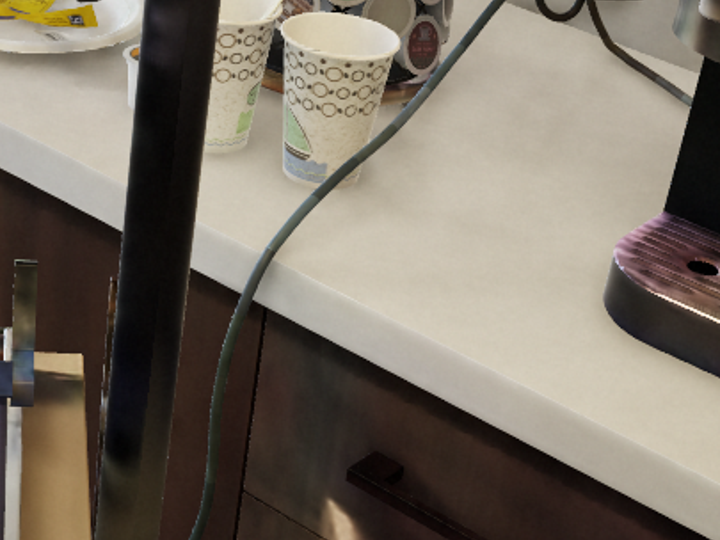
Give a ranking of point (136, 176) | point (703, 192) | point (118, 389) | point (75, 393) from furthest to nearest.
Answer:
1. point (703, 192)
2. point (75, 393)
3. point (118, 389)
4. point (136, 176)

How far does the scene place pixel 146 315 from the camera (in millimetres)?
712

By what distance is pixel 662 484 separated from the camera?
3.372 ft

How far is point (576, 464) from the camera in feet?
3.486

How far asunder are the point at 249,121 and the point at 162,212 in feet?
2.061

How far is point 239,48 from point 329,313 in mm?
231

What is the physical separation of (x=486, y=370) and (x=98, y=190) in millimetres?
349

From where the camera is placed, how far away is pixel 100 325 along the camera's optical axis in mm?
1325

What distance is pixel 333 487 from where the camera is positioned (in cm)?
122.1

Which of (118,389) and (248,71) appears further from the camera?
(248,71)

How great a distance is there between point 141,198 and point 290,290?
48.3 centimetres

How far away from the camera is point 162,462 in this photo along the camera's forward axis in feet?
2.483

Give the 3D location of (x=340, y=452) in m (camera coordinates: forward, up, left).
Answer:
(1.205, -0.131, 0.014)

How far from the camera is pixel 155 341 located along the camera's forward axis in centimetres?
71.9

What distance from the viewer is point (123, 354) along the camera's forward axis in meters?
0.724

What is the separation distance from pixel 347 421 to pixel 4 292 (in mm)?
358

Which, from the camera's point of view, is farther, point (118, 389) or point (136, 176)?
point (118, 389)

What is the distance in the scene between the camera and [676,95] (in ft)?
5.055

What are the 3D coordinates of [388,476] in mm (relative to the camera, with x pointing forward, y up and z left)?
(1157, -143, -20)

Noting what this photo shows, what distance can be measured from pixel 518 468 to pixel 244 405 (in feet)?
0.785

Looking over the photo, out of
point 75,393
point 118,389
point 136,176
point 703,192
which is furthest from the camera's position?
point 703,192

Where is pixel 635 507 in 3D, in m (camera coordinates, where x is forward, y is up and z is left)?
(1.062, -0.149, -0.173)
